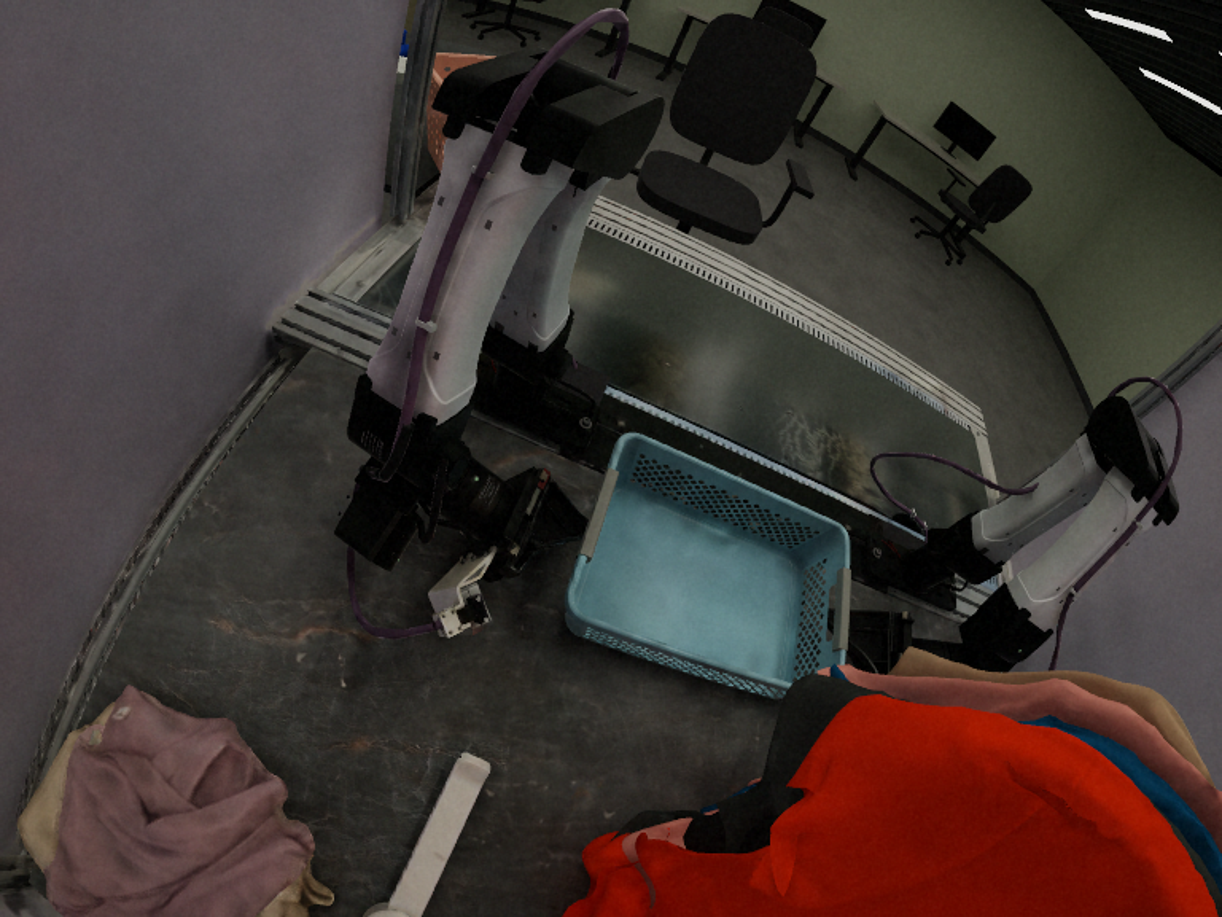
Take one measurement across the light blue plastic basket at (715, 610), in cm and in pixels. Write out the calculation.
Actual size ≈ 21.9 cm
Edge pixels: (689, 674), (752, 484)
Size in the image = √((752 - 689)² + (674 - 484)²) = 200 px
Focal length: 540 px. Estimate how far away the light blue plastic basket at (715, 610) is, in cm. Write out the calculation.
Depth = focal length · actual size / size in the image = 540 · 21.9 / 200 = 59.1 cm
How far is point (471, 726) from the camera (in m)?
0.44
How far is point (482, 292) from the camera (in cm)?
29.7
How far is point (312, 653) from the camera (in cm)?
42.1
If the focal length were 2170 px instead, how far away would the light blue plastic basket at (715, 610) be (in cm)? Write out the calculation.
Depth = focal length · actual size / size in the image = 2170 · 21.9 / 200 = 237.6 cm
